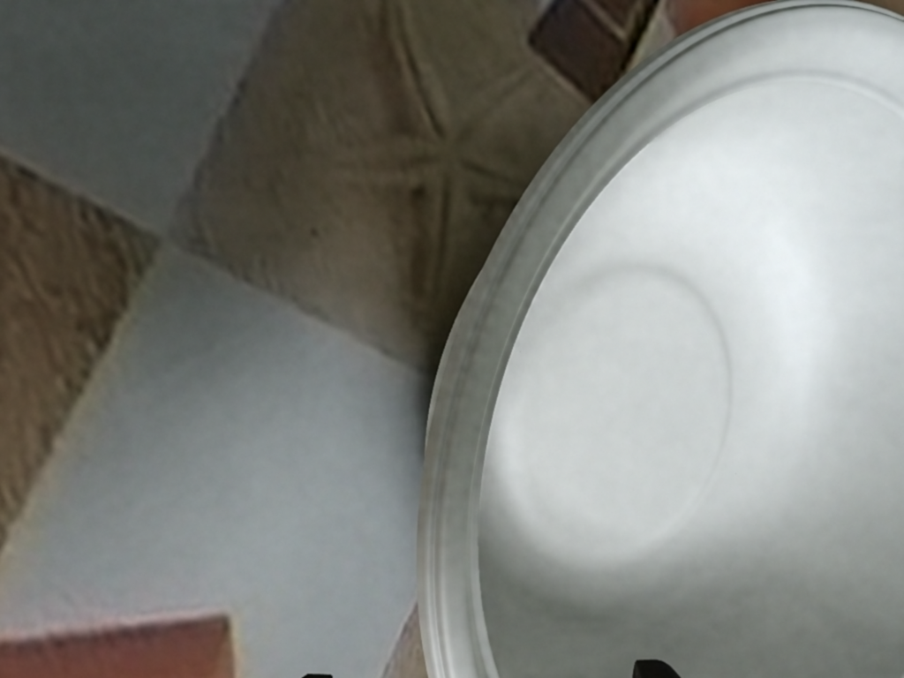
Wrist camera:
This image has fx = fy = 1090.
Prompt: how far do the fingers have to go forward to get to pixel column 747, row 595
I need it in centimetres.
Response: around 9.0cm

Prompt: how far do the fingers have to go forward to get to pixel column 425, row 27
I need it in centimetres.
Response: around 8.8cm

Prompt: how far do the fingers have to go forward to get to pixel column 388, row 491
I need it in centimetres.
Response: around 6.5cm

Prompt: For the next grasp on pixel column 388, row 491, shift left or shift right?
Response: left

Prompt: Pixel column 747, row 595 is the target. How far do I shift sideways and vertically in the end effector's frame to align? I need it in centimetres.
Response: right 5.3cm and down 5.6cm

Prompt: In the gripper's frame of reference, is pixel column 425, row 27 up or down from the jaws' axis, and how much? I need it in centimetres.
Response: up 5.3cm

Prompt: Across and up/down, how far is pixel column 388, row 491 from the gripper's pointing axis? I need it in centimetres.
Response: left 1.5cm and down 1.6cm

